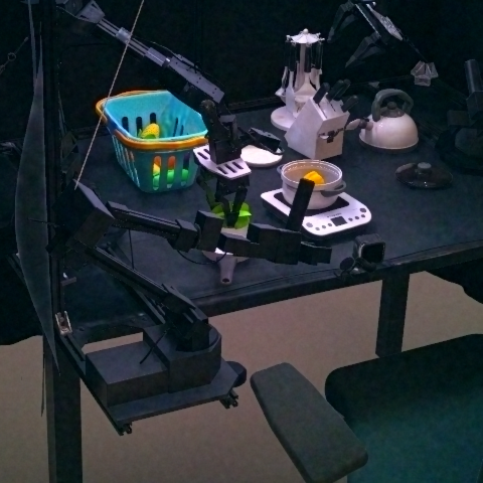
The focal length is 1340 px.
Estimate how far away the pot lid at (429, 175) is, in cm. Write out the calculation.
Actual size ≈ 11.6 cm
Edges: (394, 175), (451, 175)
Size in pixels = 451 − 394 = 57 px
Distance from the camera = focal length × actual size ÷ size in pixels = 1340 × 11.6 ÷ 57 = 272.7 cm
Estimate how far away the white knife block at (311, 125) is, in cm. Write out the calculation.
Actual size ≈ 10.7 cm
Edges: (292, 122), (343, 132)
Size in pixels = √((343 − 292)² + (132 − 122)²) = 52 px
Distance from the camera = focal length × actual size ÷ size in pixels = 1340 × 10.7 ÷ 52 = 275.7 cm
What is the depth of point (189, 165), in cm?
263.7
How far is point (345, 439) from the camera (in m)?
2.012
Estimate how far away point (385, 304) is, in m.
3.448
